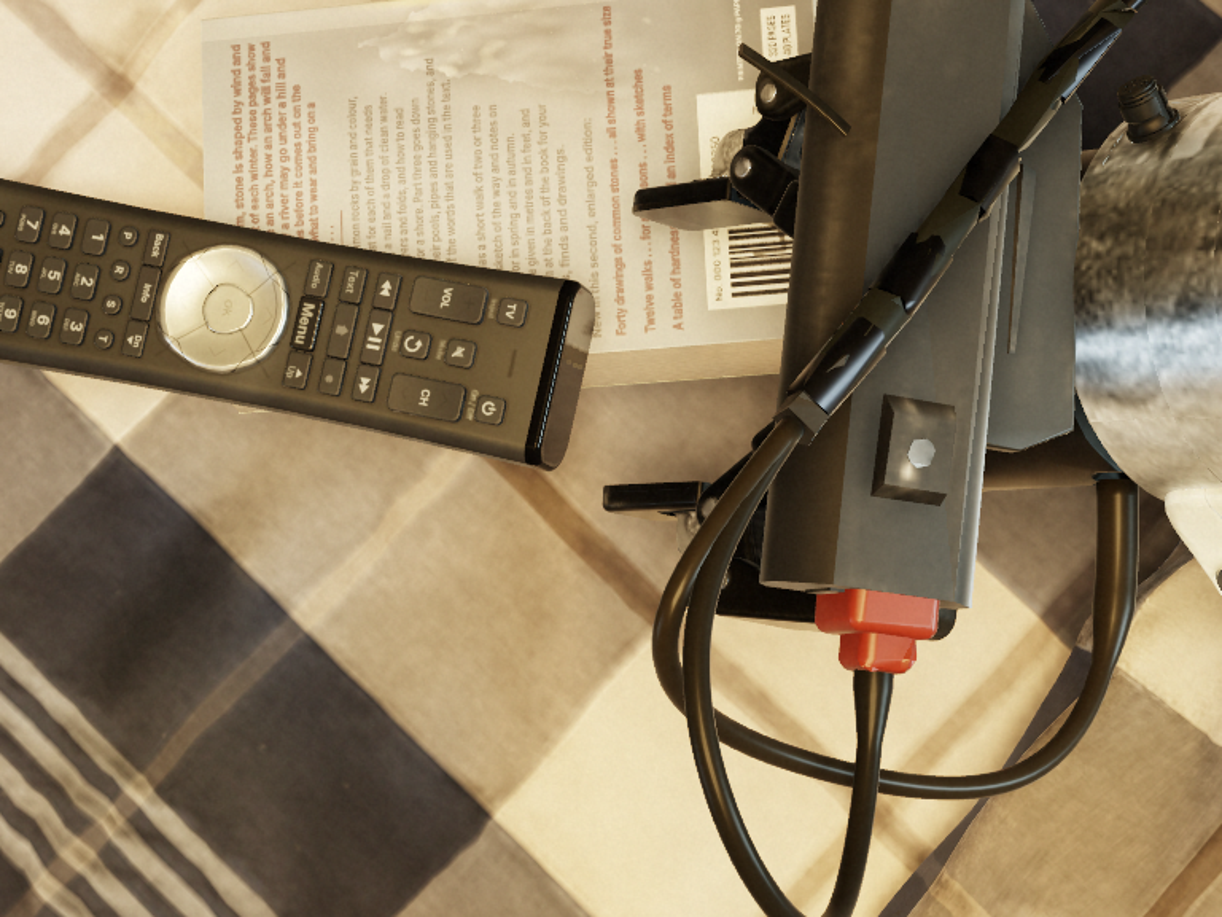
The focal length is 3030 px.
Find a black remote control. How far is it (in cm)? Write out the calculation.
Location: (236, 327)
Endpoints: (269, 410), (300, 237)
Span in pixels = √((300 - 269)² + (410 - 237)²) = 176 px
Real span ≈ 4.7 cm
Distance = focal length × real span / span in pixels = 3030 × 4.7 / 176 = 80.9 cm
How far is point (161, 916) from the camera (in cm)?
82.9
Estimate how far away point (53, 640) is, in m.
0.851
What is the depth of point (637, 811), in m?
0.829
